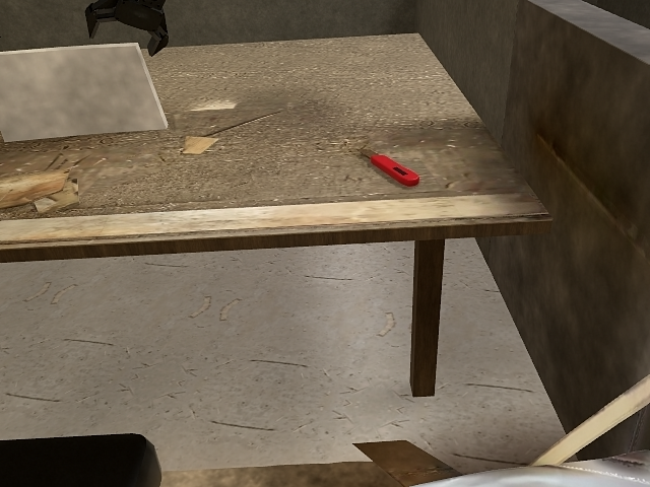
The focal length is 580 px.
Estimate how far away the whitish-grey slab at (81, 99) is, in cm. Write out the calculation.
Actual size ≈ 17.8 cm
Endpoints: (77, 45), (84, 134)
Size in pixels = sqrt((84 - 77)^2 + (134 - 45)^2) = 89 px
Distance = focal length * actual size / size in pixels = 580 * 17.8 / 89 = 116.0 cm
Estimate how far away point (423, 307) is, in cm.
132.0
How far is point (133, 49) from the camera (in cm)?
113.0
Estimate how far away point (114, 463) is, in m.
1.059
